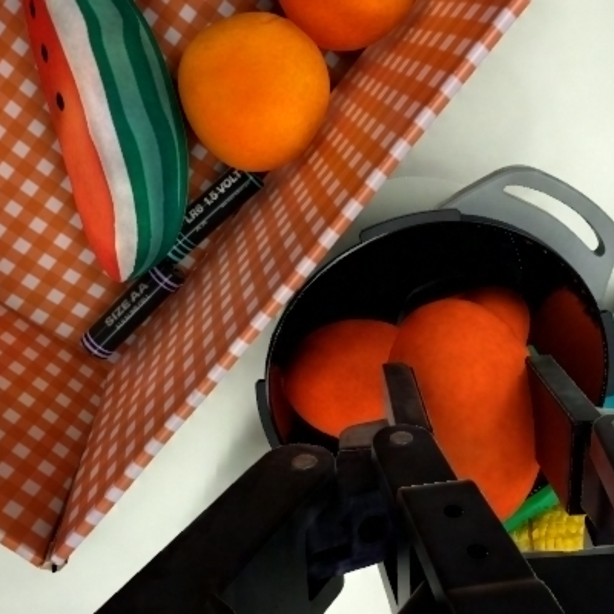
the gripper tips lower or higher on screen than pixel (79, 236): lower
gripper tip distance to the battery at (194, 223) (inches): 5.6
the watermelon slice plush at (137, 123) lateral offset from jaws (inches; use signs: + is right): -3.9
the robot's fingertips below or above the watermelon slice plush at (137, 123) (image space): below
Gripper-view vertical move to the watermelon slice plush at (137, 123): up
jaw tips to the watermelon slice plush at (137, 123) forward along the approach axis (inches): 3.6
